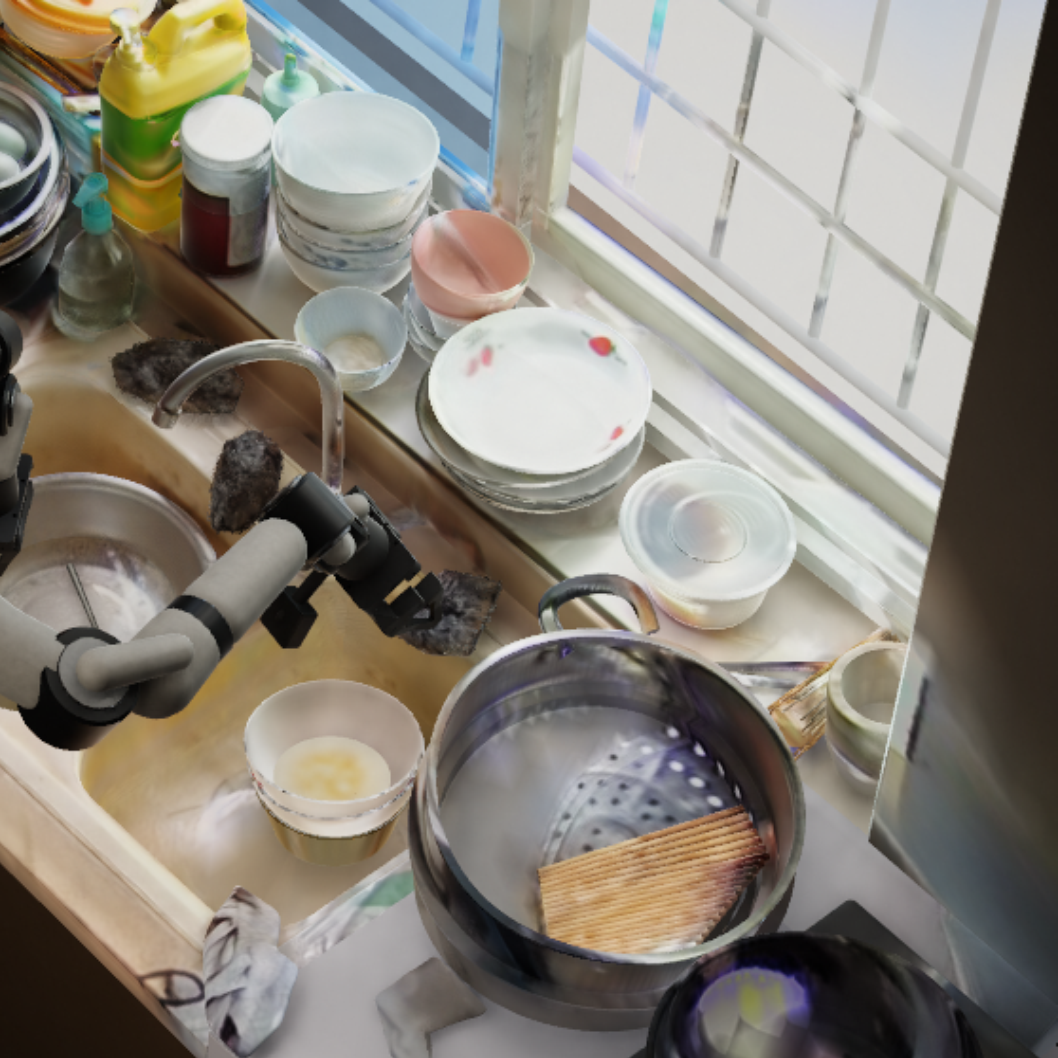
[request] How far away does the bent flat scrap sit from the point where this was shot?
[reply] 4.23 m or so.
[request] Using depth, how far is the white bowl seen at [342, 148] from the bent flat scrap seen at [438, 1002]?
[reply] About 0.91 m apart.
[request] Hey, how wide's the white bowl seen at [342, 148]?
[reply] Something like 0.15 m.
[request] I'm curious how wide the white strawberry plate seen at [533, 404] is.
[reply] Roughly 0.20 m.
